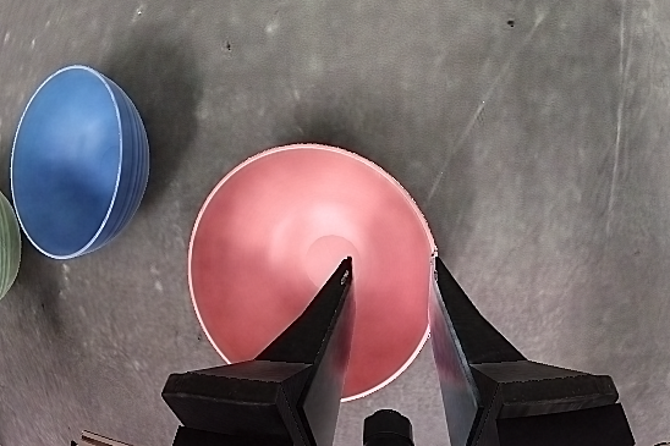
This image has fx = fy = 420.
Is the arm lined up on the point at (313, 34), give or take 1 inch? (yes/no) no
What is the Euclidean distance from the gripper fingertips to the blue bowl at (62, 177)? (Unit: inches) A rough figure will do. 13 inches
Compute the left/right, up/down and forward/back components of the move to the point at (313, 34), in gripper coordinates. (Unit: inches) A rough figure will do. left 2 inches / up 2 inches / forward 8 inches
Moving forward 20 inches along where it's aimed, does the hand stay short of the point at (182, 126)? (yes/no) no
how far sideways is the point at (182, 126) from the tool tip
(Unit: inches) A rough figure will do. left 7 inches
